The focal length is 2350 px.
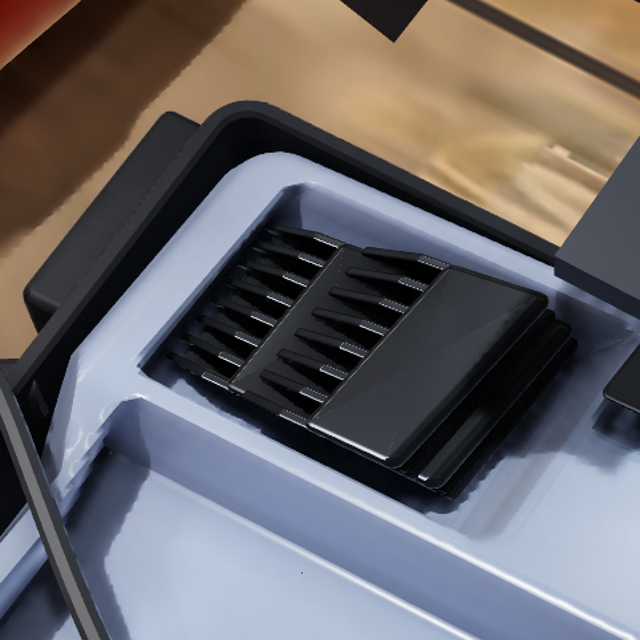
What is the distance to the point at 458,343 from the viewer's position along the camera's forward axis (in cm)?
50.1

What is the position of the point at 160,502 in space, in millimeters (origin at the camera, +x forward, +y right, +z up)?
(523, -36, -41)

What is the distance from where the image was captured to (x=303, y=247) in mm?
542

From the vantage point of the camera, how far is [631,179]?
357 mm

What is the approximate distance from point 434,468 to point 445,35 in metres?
0.149

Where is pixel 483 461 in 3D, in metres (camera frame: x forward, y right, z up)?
(0.508, 0.035, -0.031)

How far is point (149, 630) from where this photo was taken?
0.506 metres

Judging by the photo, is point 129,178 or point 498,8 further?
point 498,8

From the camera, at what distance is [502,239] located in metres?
0.529

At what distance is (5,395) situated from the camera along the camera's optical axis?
0.491m

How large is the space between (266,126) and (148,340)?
0.066 metres

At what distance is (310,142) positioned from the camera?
0.545m

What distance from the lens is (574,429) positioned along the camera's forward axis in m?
0.497

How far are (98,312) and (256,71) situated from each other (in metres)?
0.100

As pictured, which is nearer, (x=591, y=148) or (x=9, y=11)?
(x=9, y=11)

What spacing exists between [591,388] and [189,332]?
0.311ft

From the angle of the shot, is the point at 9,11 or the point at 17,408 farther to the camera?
the point at 9,11
